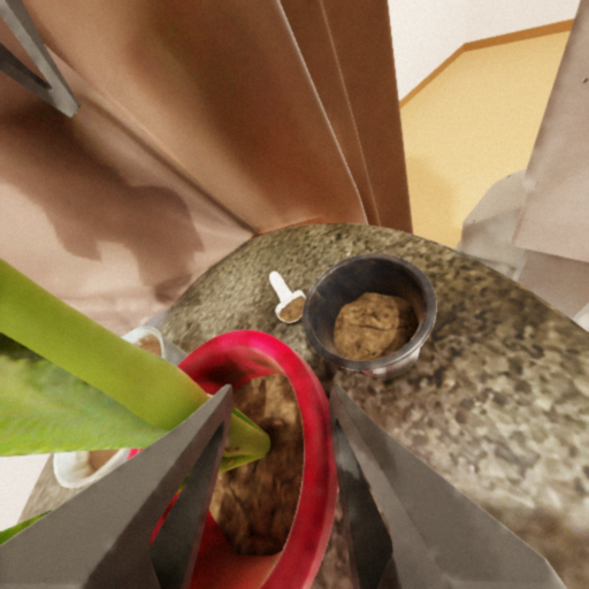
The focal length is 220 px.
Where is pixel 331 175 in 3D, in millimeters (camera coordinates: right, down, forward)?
(54, -171, 321)

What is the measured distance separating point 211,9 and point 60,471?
0.438 metres

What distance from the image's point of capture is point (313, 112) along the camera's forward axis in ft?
0.883

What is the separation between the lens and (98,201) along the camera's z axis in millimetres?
314

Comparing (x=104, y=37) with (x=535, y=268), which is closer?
(x=104, y=37)

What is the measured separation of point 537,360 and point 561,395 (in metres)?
0.024

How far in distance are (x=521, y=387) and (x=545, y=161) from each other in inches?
11.96

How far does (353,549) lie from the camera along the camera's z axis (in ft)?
0.233

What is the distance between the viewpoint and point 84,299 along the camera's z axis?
0.370 meters

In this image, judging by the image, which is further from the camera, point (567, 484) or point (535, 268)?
point (535, 268)

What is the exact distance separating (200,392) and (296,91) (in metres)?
0.316

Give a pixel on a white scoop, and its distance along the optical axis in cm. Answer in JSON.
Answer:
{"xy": [295, 301], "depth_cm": 30.1}

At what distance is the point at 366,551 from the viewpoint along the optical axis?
0.230 feet

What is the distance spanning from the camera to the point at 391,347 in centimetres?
18.4

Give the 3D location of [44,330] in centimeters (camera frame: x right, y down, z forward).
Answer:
(-5.4, 0.8, 4.8)

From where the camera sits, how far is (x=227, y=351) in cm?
16.7

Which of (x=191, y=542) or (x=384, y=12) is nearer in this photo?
(x=191, y=542)

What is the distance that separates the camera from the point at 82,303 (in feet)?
1.217
